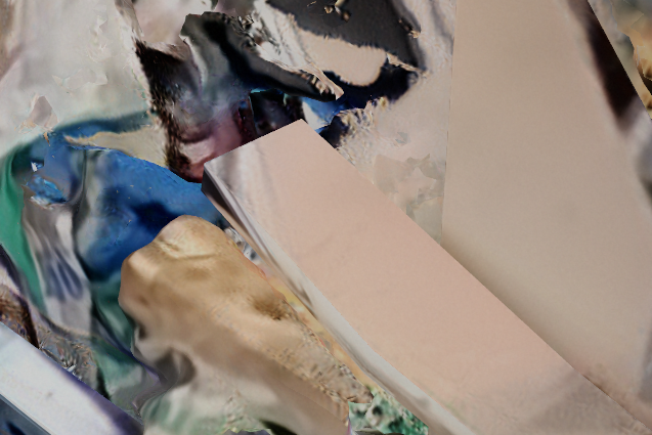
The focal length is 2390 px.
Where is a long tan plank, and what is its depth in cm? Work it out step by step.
Position in the image: (357, 253)
Opposite edges: (408, 409), (503, 303)
Size in the image = √((503 − 408)² + (409 − 303)²) = 142 px
Actual size ≈ 7.3 cm
Depth = focal length × actual size ÷ size in the image = 2390 × 7.3 ÷ 142 = 122.9 cm
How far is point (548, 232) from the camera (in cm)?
124.5
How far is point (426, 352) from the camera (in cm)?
121.5
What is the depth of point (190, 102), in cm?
136.2
